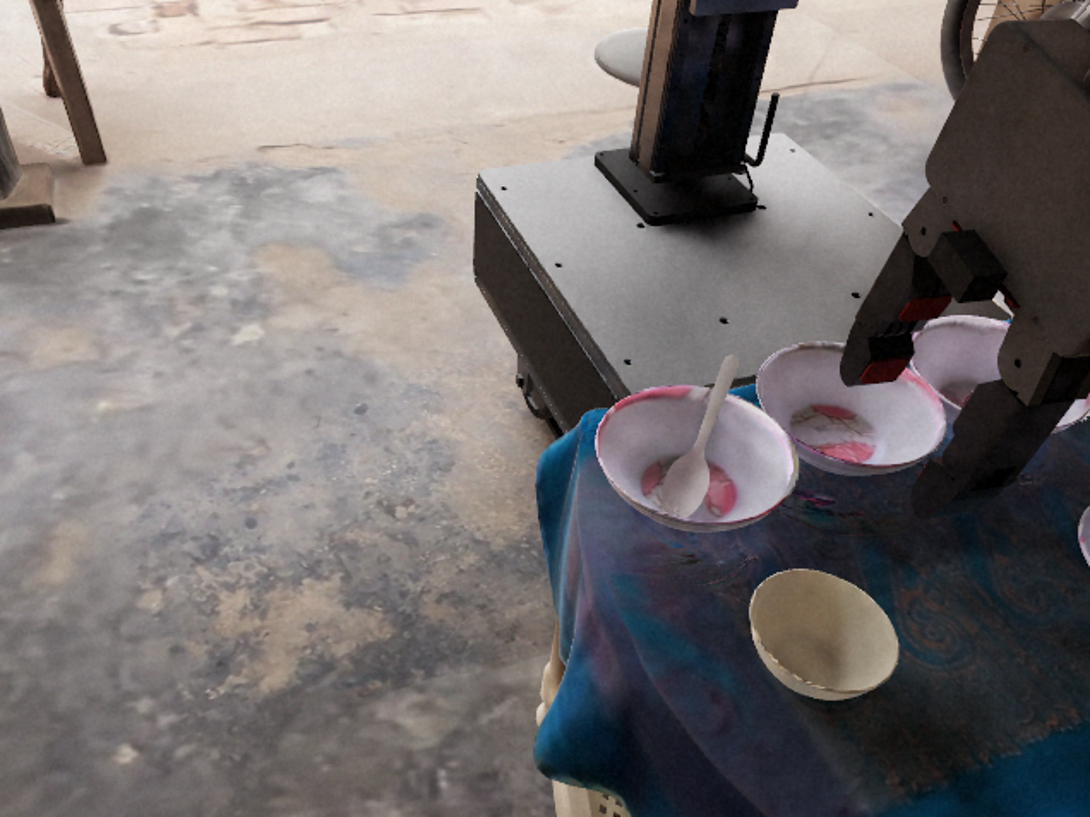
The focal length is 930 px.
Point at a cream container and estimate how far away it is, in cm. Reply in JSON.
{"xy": [857, 638], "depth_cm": 63.2}
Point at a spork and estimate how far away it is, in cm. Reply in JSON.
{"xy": [682, 482], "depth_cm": 75.3}
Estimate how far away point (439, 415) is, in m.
1.540
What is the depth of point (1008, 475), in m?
0.619
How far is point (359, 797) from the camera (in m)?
1.047
